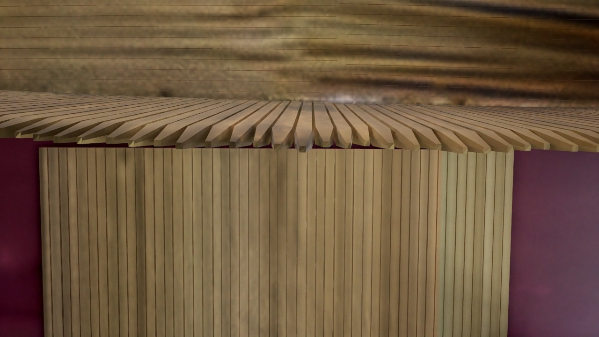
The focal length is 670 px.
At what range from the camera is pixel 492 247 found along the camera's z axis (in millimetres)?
112

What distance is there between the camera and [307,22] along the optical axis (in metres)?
0.106

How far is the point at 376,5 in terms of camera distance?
4.17 inches

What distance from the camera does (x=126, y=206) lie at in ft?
0.361

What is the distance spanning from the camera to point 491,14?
106 millimetres

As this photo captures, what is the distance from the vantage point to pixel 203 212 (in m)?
0.110

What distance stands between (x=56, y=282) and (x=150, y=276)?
16mm

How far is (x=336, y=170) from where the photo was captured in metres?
0.110

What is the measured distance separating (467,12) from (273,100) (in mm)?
34

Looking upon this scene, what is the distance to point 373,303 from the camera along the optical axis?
0.112m

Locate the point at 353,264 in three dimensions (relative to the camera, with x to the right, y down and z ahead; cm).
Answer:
(0.9, 1.6, 11.1)

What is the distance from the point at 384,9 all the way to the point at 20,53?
0.058 m

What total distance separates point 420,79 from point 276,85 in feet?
0.076

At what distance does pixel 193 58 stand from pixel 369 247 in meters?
0.042

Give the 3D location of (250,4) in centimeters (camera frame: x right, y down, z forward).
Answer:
(-0.8, -2.6, 10.5)

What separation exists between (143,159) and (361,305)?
1.71 inches

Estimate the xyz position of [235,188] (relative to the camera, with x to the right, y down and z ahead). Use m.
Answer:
(-0.011, 0.003, 0.110)

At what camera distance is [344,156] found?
110mm
